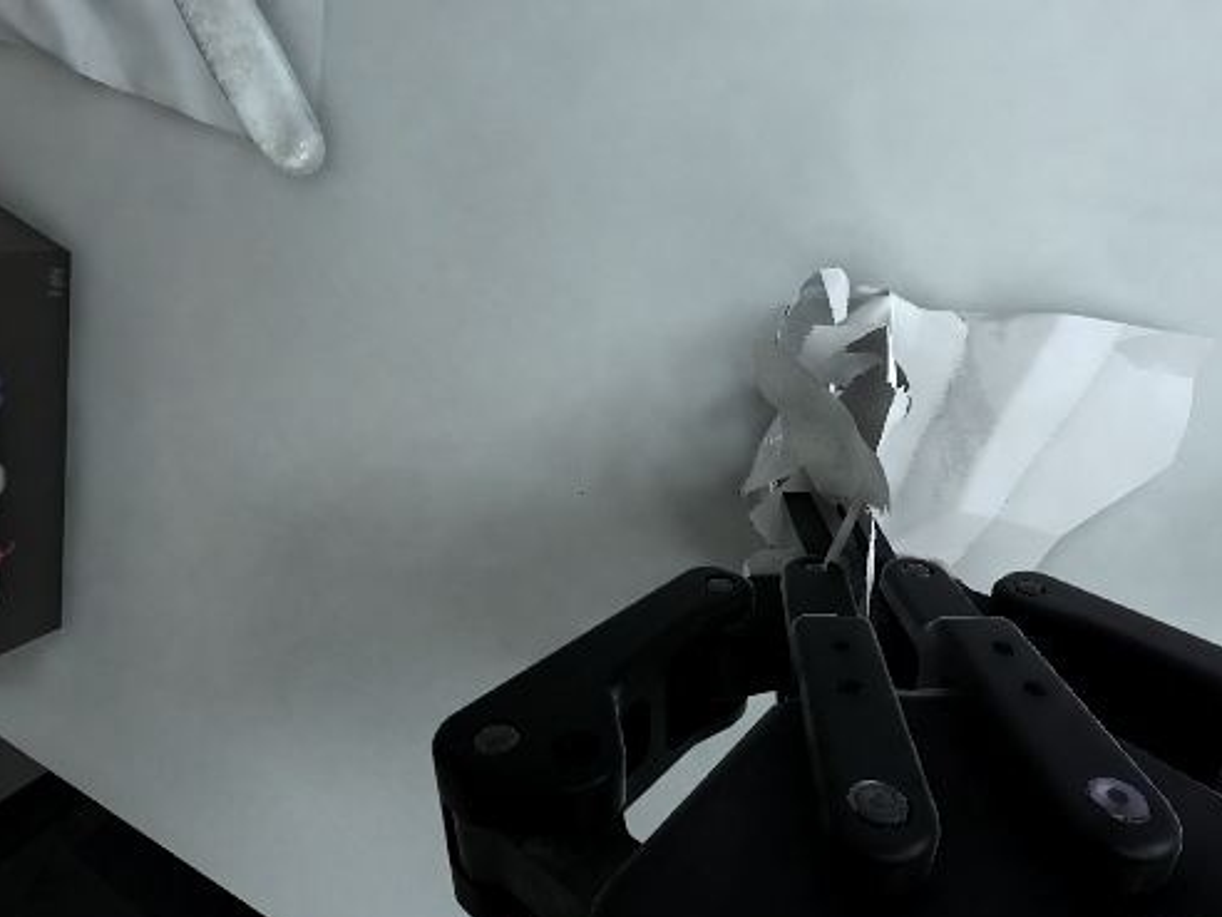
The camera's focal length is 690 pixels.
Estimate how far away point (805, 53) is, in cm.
19.0
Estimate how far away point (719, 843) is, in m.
0.073
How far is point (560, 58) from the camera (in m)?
0.210
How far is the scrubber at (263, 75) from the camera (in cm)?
23.3
